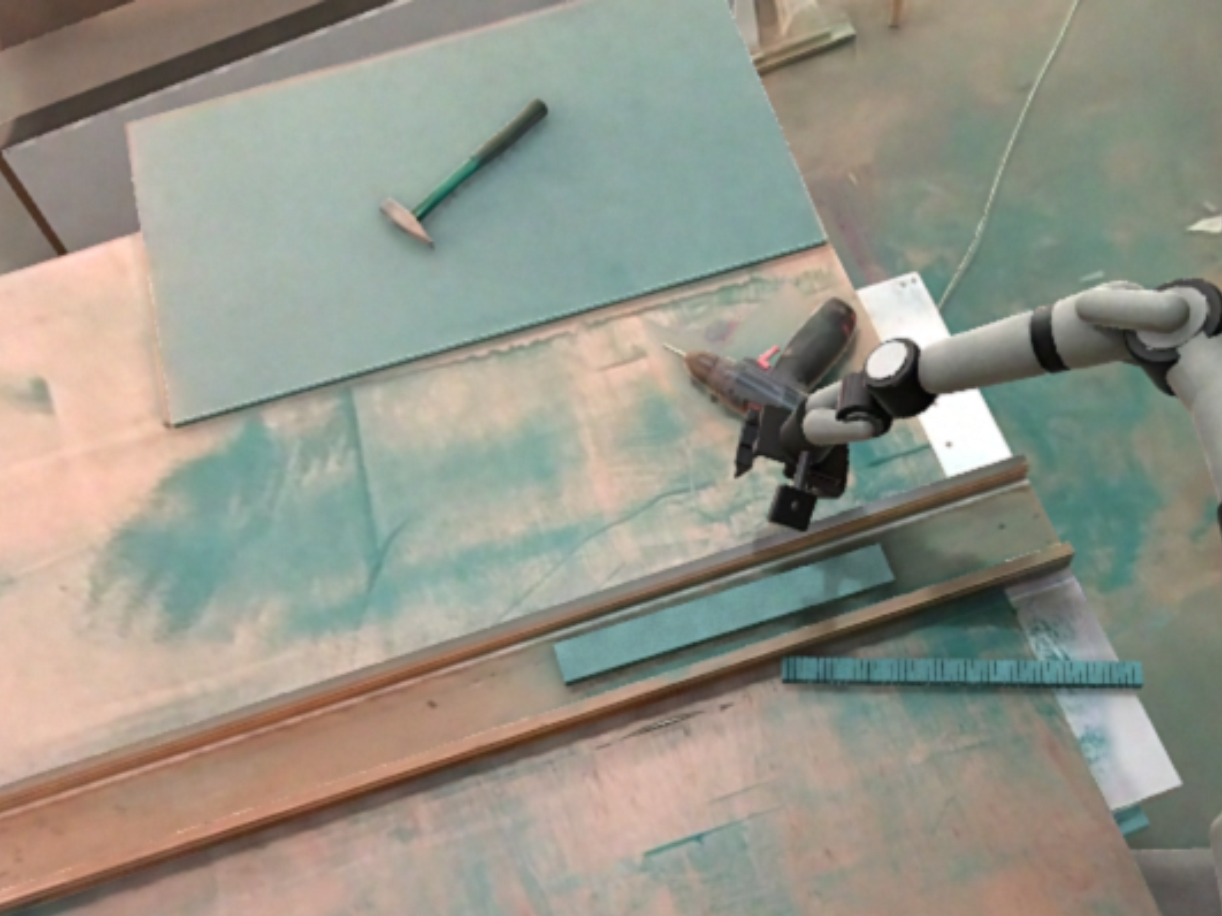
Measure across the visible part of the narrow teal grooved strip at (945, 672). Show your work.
True span ≈ 39.4 cm
Edges: (782, 670), (1141, 675)
Span in pixels = sqrt((1141 - 782)^2 + (675 - 670)^2) = 359 px
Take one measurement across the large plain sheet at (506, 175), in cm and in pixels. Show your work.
True span ≈ 89.0 cm
Edges: (149, 276), (770, 101)
Span in pixels = sqrt((770 - 149)^2 + (276 - 101)^2) = 645 px
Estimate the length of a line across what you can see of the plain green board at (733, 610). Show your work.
True span ≈ 39.9 cm
Edges: (559, 665), (888, 563)
Span in pixels = sqrt((888 - 559)^2 + (665 - 563)^2) = 344 px
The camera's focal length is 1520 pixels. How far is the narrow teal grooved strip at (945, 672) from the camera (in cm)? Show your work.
Depth = focal length * true span / span in pixels = 1520 * 39.4 / 359 = 166.8 cm
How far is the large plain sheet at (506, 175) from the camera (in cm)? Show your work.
Depth = focal length * true span / span in pixels = 1520 * 89.0 / 645 = 209.7 cm
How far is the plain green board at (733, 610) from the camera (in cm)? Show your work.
Depth = focal length * true span / span in pixels = 1520 * 39.9 / 344 = 176.3 cm
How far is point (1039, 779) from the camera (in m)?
1.666
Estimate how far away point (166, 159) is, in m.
2.185
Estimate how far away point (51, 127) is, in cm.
275.0
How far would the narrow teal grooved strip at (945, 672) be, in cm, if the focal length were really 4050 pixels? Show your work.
Depth = focal length * true span / span in pixels = 4050 * 39.4 / 359 = 444.5 cm
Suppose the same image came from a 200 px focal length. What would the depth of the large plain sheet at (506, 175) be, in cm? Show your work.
Depth = focal length * true span / span in pixels = 200 * 89.0 / 645 = 27.6 cm
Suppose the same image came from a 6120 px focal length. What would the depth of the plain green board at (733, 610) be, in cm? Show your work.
Depth = focal length * true span / span in pixels = 6120 * 39.9 / 344 = 709.8 cm
